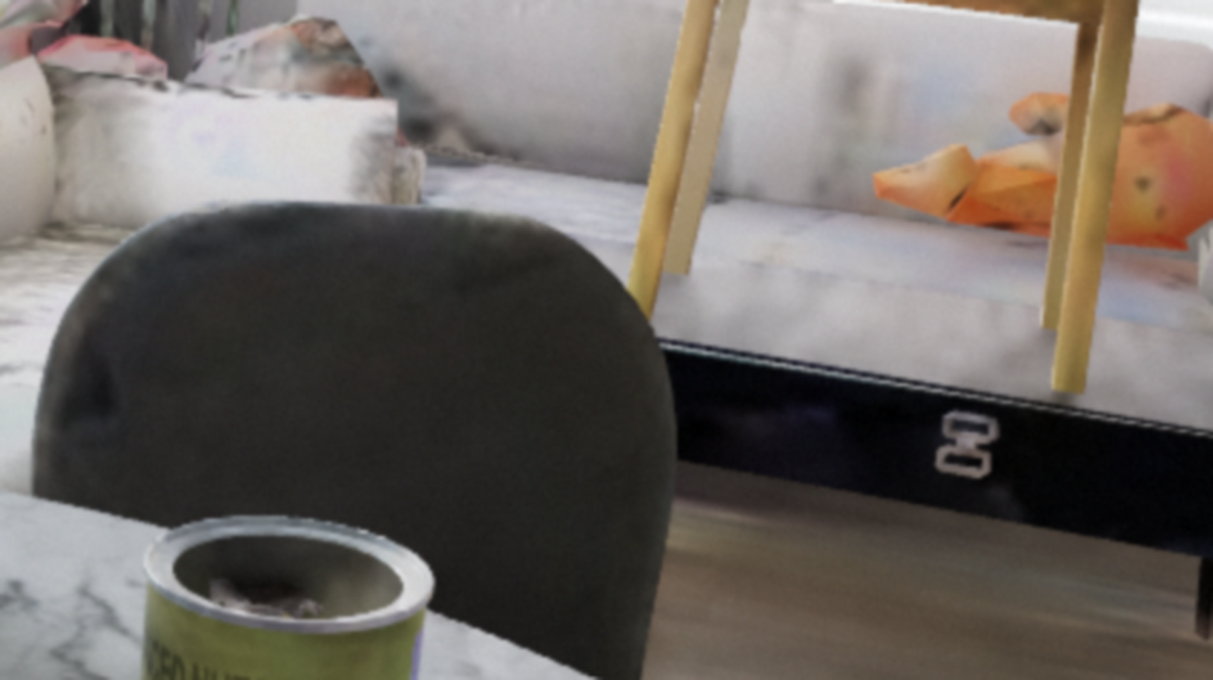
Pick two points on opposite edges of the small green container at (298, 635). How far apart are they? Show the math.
True size ≈ 8.1 cm
Edges: (141, 662), (417, 676)
Apparent size = √((417 − 141)² + (676 − 662)²) = 276 px
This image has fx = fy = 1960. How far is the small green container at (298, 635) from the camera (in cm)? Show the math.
Distance = focal length × true size ÷ apparent size = 1960 × 8.1 ÷ 276 = 57.5 cm
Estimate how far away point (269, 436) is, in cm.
121.2
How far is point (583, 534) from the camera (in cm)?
128.0
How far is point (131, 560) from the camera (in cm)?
74.6
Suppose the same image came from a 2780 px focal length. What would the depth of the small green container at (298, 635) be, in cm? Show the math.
Distance = focal length × true size ÷ apparent size = 2780 × 8.1 ÷ 276 = 81.6 cm
